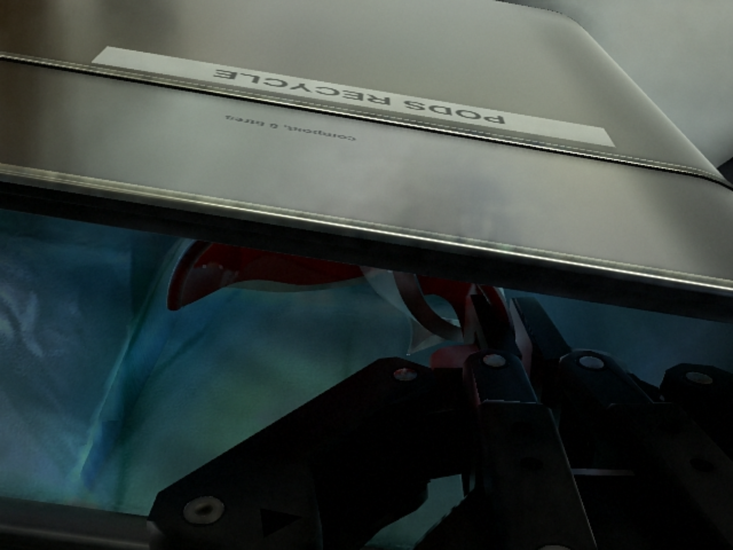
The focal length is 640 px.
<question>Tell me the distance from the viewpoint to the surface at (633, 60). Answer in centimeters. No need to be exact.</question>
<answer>Approximately 29 cm.</answer>
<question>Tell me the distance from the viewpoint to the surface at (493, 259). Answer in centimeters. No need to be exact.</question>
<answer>Approximately 11 cm.</answer>
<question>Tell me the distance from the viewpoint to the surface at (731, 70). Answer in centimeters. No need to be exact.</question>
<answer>Approximately 29 cm.</answer>
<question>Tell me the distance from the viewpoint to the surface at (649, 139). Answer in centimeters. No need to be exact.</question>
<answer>Approximately 16 cm.</answer>
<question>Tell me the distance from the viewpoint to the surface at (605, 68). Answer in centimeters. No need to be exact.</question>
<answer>Approximately 21 cm.</answer>
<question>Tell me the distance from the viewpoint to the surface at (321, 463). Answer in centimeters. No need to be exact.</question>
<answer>Approximately 10 cm.</answer>
